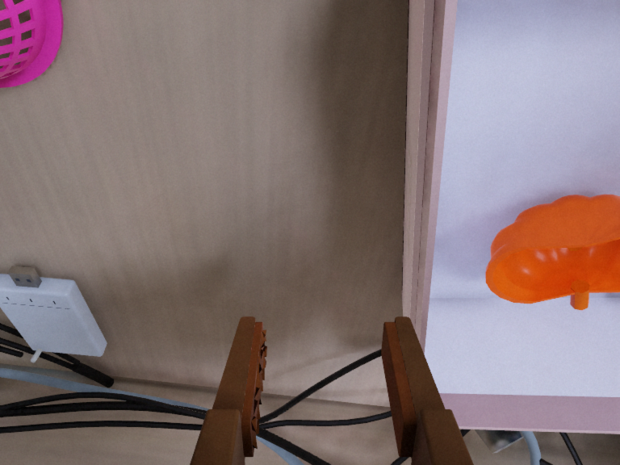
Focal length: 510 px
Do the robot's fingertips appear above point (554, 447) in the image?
Yes.
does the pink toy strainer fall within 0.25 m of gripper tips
Yes.
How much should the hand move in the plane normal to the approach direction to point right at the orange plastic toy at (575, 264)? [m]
right by 0.106, down by 0.019
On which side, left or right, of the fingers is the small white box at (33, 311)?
left
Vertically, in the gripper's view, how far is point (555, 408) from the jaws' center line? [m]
down by 0.076
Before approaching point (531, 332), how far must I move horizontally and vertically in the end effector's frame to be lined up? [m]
right by 0.101, down by 0.064
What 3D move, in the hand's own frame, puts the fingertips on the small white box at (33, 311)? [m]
left by 0.160, down by 0.084, forward by 0.116
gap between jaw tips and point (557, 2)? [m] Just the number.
0.117
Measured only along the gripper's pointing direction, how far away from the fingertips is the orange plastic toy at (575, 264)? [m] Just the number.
0.066
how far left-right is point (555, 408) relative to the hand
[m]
right by 0.101
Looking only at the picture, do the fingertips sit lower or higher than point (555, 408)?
Higher.
